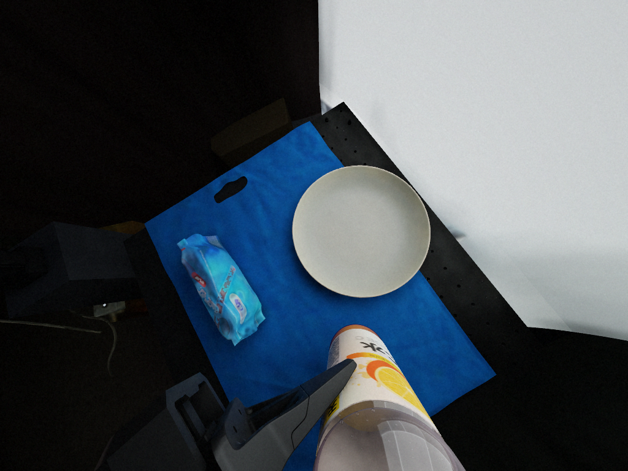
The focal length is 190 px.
Which would the camera see as farther away: the plate seen at (346, 238) or the blue packet seen at (209, 254)? Answer in JSON.
Answer:
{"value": "plate"}
How far into the scene is the point at (214, 250), counting from the camera? Answer in centimetres. Answer in JSON.
Answer:
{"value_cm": 28.0}
distance from the blue packet seen at (209, 254) to the point at (214, 250)? Answer in centimetres. Answer in JSON.
Answer:
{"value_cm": 1.9}
